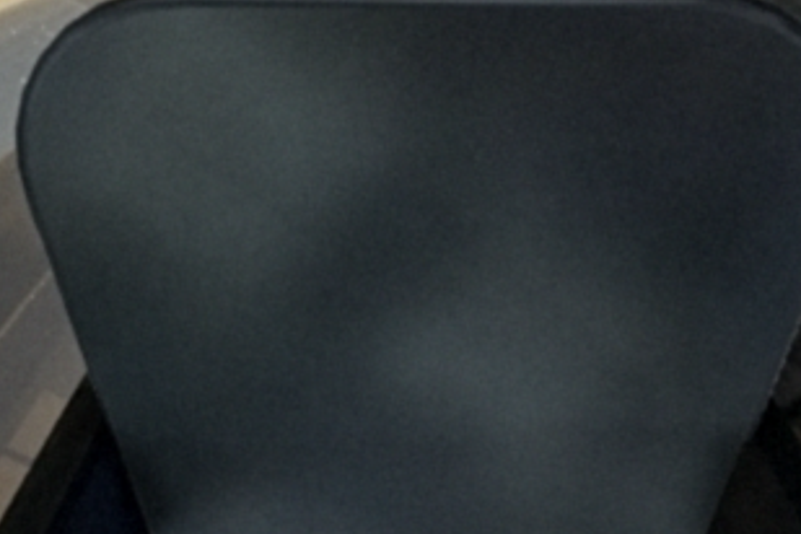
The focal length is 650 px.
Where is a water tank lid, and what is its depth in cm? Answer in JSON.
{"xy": [364, 439], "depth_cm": 7.7}
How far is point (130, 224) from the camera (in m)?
0.062
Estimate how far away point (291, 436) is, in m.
0.077
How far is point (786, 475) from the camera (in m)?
0.071
